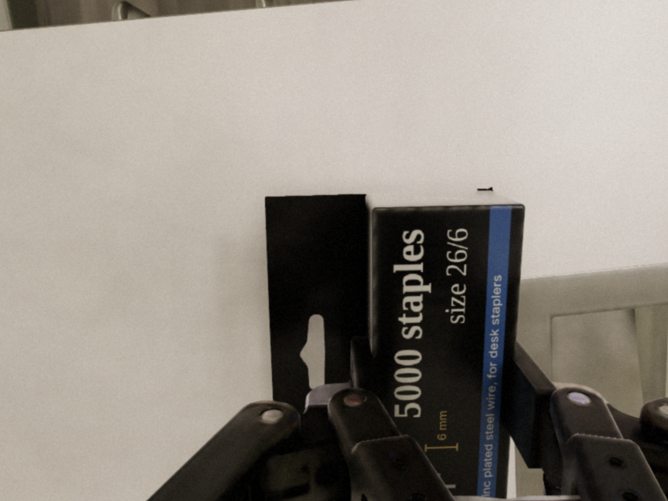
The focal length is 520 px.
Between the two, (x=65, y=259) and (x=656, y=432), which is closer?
(x=656, y=432)

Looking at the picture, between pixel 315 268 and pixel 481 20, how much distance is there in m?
0.117

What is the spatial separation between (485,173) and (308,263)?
89 millimetres

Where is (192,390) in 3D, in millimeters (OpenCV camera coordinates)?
(-61, 61, 231)

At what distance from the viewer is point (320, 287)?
0.559ft

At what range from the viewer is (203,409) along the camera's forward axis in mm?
233

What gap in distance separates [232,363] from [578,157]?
169 mm

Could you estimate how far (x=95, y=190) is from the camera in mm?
210

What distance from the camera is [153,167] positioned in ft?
0.683

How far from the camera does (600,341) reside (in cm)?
39.8

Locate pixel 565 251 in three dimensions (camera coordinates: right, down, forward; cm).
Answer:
(9.8, 0.0, 21.8)

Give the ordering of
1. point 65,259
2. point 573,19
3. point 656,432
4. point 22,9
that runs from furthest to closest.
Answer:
1. point 22,9
2. point 65,259
3. point 573,19
4. point 656,432

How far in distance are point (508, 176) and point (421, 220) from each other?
0.090 m

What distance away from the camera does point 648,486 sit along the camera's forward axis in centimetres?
8.5

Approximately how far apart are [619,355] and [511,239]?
1.058 feet

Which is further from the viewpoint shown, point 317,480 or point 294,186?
point 294,186

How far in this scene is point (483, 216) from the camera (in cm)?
13.7

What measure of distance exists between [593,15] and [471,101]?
57 mm

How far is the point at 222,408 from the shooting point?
9.18 inches

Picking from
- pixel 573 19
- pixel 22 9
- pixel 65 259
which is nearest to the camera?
pixel 573 19

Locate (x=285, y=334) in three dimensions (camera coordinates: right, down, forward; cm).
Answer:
(-1.6, 2.7, 17.4)

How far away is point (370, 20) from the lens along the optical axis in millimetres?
196
